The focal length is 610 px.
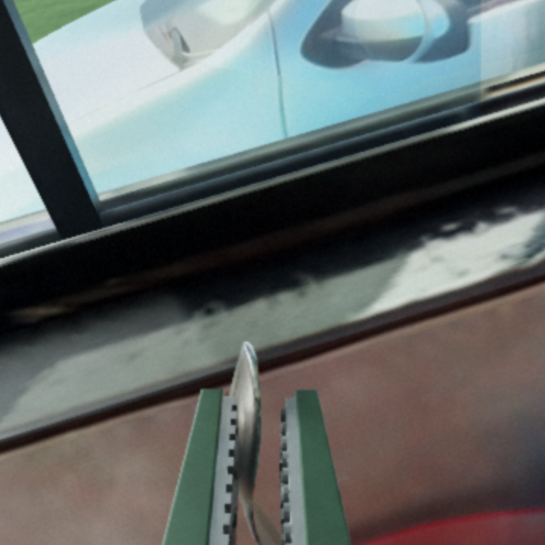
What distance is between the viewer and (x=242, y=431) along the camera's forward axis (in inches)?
5.28

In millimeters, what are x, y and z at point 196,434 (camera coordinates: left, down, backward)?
(15, 32, -118)

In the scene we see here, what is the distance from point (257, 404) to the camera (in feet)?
0.406

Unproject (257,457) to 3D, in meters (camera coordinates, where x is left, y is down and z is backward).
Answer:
(0.003, 0.038, -0.126)

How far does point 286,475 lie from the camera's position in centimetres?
11.3

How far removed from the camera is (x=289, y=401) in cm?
12.8

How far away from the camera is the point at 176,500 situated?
0.104 meters

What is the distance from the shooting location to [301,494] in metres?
0.106

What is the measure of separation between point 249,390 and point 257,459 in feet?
0.046

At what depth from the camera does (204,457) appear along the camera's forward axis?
0.113 m

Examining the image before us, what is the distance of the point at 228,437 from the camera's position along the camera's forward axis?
11.8 cm

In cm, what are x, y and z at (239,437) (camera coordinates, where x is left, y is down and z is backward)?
(0.8, 3.7, -13.6)

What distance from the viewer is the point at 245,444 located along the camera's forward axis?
0.132 metres
